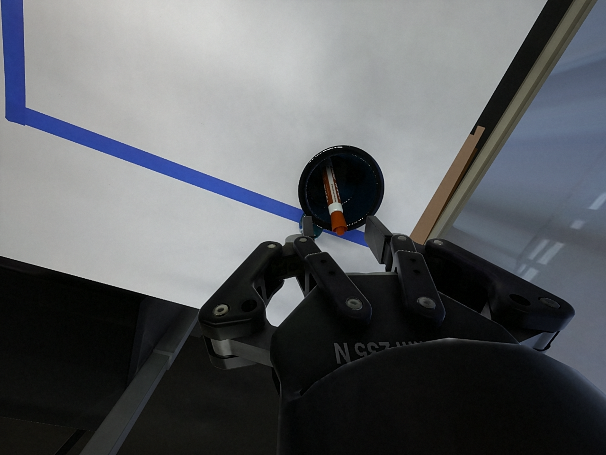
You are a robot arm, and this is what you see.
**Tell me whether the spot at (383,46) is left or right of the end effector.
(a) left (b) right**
(b) right

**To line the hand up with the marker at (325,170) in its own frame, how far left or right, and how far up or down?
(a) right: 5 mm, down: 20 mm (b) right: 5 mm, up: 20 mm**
(b) right: 5 mm, up: 20 mm

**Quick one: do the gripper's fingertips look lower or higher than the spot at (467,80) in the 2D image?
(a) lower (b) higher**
(a) lower

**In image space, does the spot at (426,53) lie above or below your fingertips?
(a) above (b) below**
(a) above

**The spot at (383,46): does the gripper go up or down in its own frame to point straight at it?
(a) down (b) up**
(b) up

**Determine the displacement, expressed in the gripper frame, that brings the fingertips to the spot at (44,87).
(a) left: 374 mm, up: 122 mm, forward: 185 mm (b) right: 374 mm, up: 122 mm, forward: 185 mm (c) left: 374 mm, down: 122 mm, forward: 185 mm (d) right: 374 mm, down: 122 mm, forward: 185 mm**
(a) left: 374 mm, up: 122 mm, forward: 185 mm

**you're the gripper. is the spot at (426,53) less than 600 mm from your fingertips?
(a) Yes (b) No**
(a) Yes

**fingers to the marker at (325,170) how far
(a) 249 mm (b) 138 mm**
(b) 138 mm

